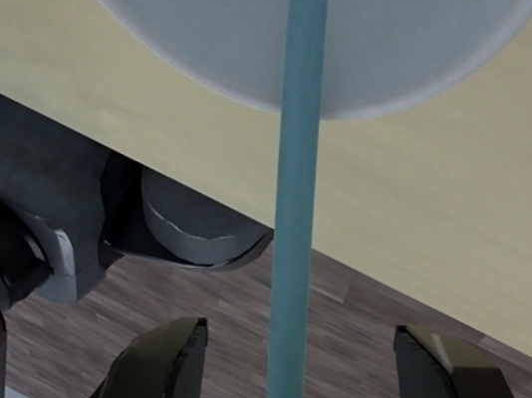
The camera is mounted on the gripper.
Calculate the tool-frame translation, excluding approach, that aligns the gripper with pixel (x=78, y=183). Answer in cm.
left by 13.9 / down by 6.8
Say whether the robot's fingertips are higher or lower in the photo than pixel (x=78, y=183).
lower
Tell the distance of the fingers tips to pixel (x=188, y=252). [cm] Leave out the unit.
29.6
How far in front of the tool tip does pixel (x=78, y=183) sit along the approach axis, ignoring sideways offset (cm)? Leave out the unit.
26.4
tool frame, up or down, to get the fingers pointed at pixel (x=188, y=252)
down
